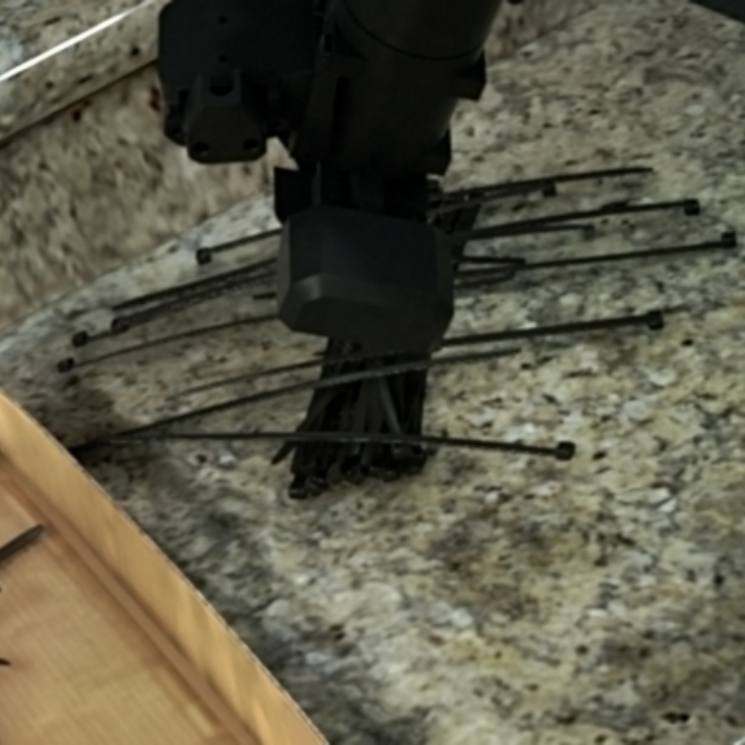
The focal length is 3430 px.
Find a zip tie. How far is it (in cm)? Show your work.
Location: (115, 326)
Opposite edges: (110, 329), (268, 271)
Span in pixels = √((268 − 110)² + (329 − 271)²) = 168 px
True span ≈ 7.0 cm
Depth = focal length × true span / span in pixels = 3430 × 7.0 / 168 = 142.9 cm
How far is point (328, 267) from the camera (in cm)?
121.8
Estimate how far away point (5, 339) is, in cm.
147.6
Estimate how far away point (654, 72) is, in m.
1.515
